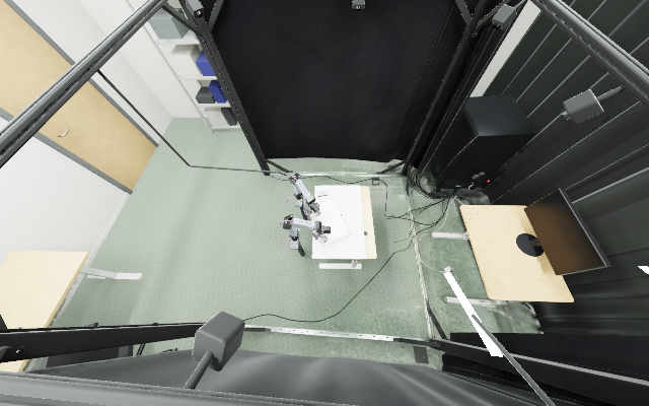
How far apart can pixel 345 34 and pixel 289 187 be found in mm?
1902

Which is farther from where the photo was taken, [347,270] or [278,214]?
[278,214]

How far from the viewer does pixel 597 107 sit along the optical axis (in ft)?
2.380

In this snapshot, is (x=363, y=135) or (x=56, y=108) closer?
(x=56, y=108)

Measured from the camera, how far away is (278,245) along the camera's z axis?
2611 millimetres

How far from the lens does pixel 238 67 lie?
1.901m

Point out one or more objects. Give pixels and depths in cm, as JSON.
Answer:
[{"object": "white board", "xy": [352, 207], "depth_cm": 215.6}]

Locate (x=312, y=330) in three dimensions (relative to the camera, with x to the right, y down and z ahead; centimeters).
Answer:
(-11.9, 129.8, 211.3)

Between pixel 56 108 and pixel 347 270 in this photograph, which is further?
pixel 347 270

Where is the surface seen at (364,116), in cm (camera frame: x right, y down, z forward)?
(44.9, -97.1, 232.0)

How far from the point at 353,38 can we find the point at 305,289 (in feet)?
8.016

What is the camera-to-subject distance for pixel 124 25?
992 millimetres

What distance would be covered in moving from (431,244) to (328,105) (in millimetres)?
2030

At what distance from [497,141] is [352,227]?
1687 millimetres

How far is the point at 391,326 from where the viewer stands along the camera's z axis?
7.020ft

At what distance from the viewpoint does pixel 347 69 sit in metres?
1.882

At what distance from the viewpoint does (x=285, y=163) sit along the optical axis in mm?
3244

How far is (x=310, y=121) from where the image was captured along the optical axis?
2.449 m
